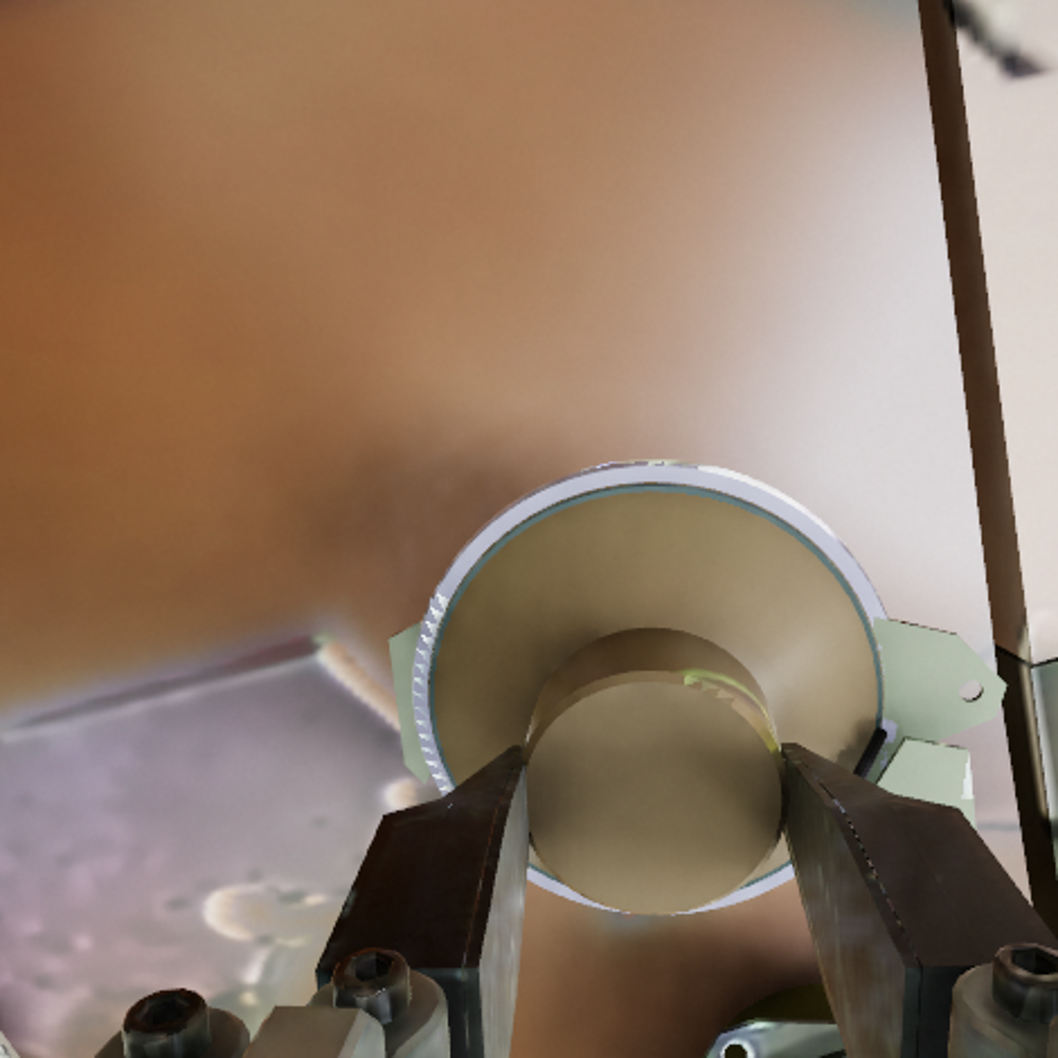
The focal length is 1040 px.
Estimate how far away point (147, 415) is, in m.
0.186
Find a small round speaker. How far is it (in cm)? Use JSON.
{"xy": [649, 617], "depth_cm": 13.7}
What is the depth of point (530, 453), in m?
0.194
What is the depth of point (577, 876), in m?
0.129
